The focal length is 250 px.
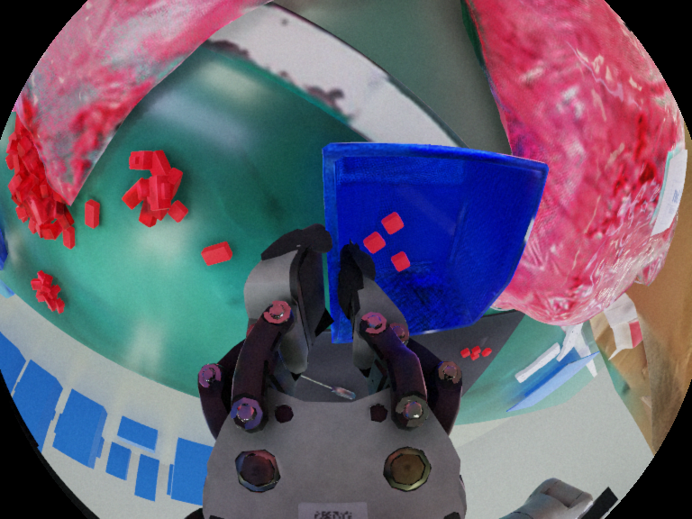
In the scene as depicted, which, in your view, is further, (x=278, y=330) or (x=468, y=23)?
(x=468, y=23)

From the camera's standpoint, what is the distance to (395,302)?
0.183 meters

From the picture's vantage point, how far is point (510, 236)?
0.128m

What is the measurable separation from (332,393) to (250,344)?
0.287 meters

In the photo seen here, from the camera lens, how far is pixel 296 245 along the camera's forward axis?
0.296ft

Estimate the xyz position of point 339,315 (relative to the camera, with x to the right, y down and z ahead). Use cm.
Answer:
(-0.4, 3.1, 13.5)

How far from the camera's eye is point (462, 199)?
0.550 feet

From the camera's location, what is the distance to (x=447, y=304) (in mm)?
184

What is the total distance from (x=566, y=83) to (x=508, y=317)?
28.1 centimetres

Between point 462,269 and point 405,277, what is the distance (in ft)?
0.150

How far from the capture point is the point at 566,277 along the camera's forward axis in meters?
0.130

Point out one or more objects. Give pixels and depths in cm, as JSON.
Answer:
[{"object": "red rectangular block", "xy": [93, 210], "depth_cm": 12.2}]

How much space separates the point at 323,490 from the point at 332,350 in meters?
0.209

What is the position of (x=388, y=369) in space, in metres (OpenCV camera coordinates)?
(0.012, 0.032, 0.067)

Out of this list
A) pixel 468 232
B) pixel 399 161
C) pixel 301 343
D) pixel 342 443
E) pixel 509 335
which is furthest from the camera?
pixel 509 335

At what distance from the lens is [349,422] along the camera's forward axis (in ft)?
0.191

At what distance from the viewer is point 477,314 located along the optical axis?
169mm

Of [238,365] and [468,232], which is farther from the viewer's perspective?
[468,232]
